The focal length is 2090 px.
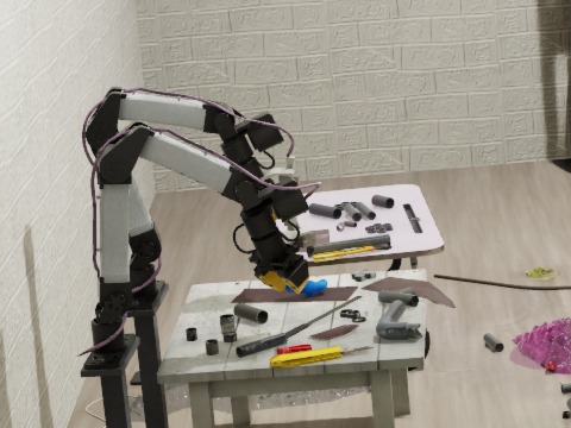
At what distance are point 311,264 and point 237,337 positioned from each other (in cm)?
71.3

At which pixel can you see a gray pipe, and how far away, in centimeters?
[395, 332], 402.6 centimeters

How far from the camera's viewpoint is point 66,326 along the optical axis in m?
4.806

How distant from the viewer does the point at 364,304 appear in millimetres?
4309

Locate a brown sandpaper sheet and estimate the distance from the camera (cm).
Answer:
(432, 295), 435.3 cm

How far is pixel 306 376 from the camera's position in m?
3.984

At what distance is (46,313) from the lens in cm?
455.0

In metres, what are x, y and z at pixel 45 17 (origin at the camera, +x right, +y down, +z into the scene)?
(-0.561, -0.460, 4.889)

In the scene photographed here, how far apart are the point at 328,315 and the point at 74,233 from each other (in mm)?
1016

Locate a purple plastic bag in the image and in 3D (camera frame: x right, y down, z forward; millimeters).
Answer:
[534, 350], at (580, 317, 4866)

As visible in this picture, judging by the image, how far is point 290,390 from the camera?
13.097 feet

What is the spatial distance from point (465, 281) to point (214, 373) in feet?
5.692

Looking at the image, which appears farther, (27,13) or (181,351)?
(27,13)

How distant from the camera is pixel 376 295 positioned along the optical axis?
14.341ft

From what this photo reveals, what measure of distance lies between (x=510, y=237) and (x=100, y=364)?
226.6 cm

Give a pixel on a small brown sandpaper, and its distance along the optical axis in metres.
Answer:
(338, 333), 4.101 metres

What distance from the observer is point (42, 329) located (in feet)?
14.662

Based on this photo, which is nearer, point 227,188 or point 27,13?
point 227,188

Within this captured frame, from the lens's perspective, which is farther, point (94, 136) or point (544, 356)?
point (544, 356)

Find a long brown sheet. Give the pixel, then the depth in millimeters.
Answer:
(265,295), 4443 millimeters

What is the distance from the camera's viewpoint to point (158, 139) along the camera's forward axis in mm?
3973

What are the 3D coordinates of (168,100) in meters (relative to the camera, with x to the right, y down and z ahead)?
(-0.244, -0.237, 4.356)
